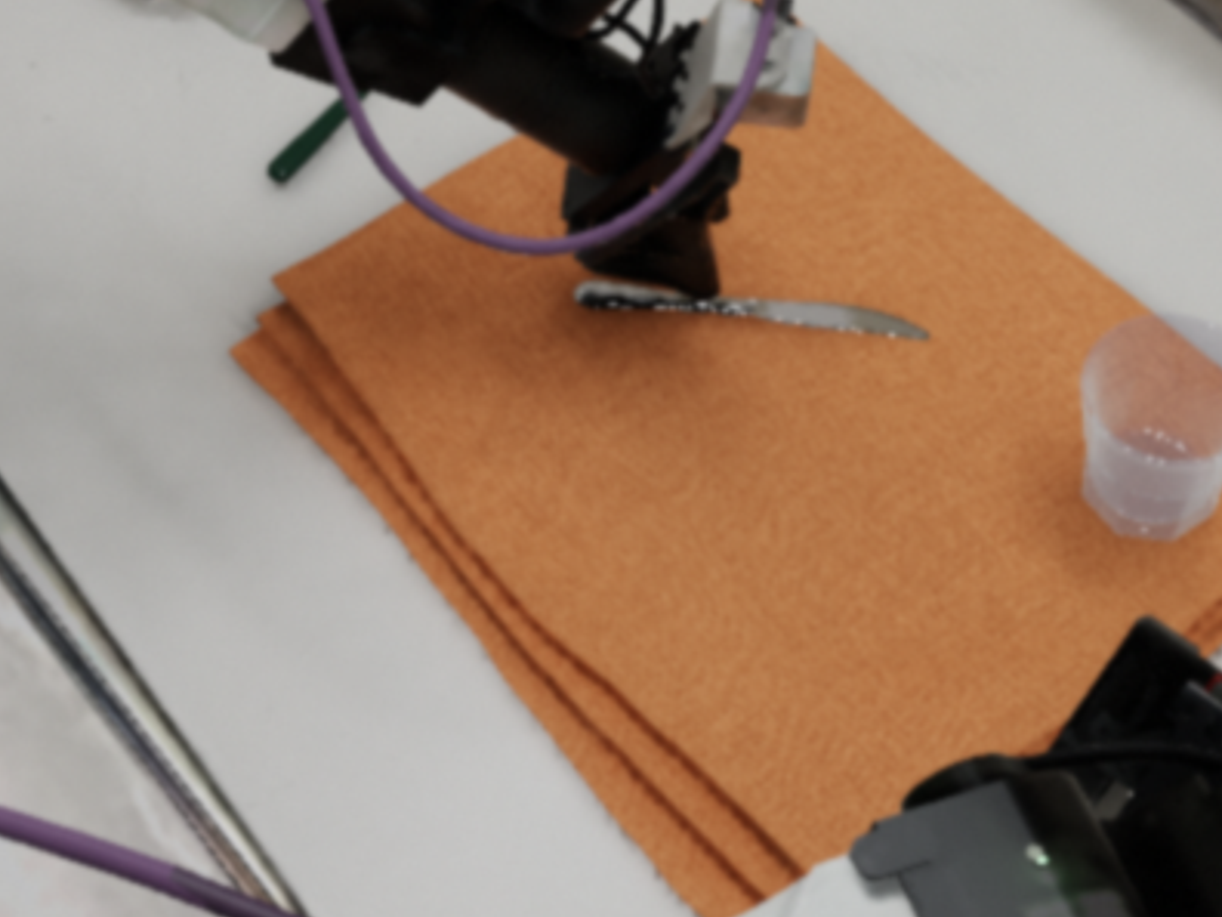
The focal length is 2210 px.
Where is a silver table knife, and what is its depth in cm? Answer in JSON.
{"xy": [828, 313], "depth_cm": 116.6}
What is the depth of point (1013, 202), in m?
1.210
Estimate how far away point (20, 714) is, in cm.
106.7
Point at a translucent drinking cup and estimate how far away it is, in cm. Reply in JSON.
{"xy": [1137, 378], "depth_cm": 107.5}
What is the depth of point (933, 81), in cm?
126.1
